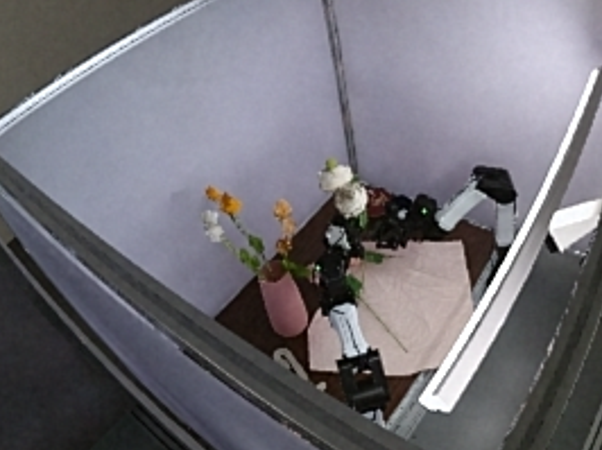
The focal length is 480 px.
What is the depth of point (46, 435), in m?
1.242
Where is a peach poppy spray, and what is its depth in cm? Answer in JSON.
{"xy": [288, 225], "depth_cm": 129.5}
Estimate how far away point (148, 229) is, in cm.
133.0
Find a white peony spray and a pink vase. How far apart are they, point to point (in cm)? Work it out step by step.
White peony spray: pixel (333, 179), depth: about 117.1 cm
Pink vase: pixel (286, 317), depth: about 145.4 cm
Gap across the image: about 42.4 cm
Depth gap = 145.4 - 117.1 = 28.3 cm
Distance = sqrt(gap across the image^2 + depth gap^2) = sqrt(42.4^2 + 28.3^2) = 51.0 cm
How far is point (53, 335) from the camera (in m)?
1.180
